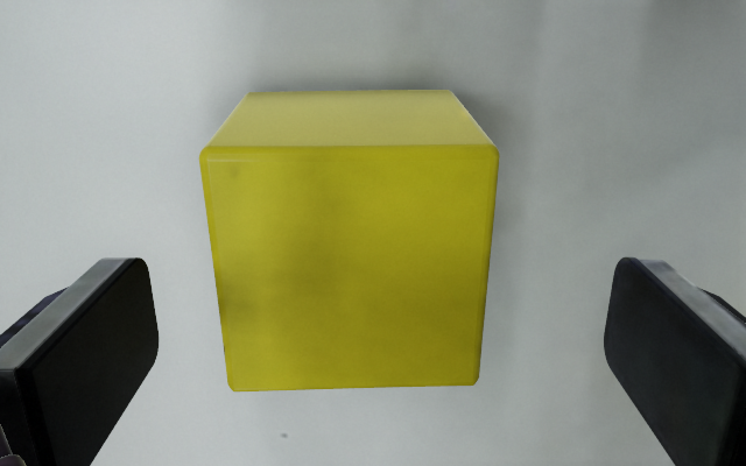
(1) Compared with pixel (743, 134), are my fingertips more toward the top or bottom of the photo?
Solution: The fingertips are nearer the bottom of the photo than pixel (743, 134).
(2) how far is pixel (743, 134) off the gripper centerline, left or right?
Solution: Should be 92 mm to the right.
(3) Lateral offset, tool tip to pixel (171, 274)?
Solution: Close to 56 mm to the left.
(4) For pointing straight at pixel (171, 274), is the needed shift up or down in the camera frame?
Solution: Needs to go down.
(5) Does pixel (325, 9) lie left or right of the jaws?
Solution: It's left for pixel (325, 9).
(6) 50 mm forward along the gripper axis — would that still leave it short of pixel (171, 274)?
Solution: No
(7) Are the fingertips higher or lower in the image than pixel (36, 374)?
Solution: In the image, the fingertips appear higher than pixel (36, 374).
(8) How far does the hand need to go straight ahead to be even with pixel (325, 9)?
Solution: Pixel (325, 9): 31 mm.
